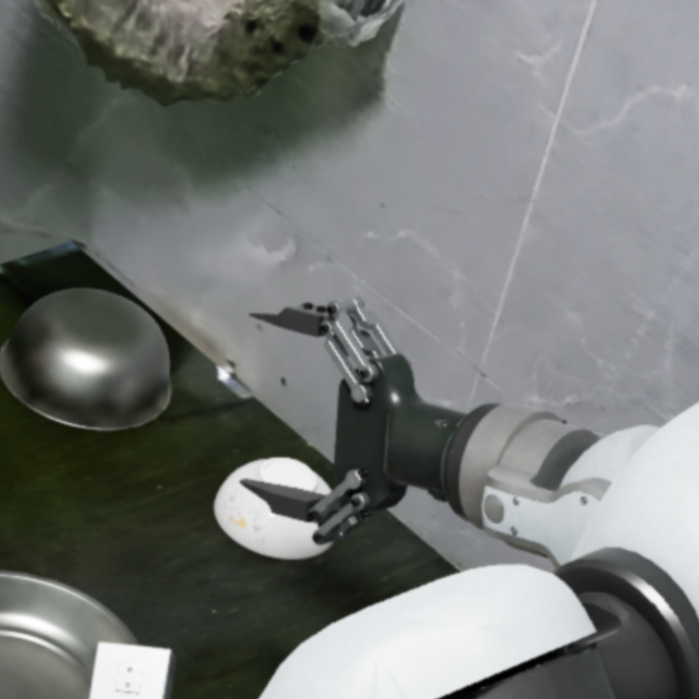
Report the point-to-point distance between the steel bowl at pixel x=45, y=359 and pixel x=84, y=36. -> They're about 0.9 feet apart.
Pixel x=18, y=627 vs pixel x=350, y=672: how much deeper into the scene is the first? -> Approximately 2.7 feet.
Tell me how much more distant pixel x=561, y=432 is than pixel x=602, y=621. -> 1.4 feet.
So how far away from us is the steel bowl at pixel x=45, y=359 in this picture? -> Looks like 8.2 feet.
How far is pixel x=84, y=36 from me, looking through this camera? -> Looks like 7.7 feet.
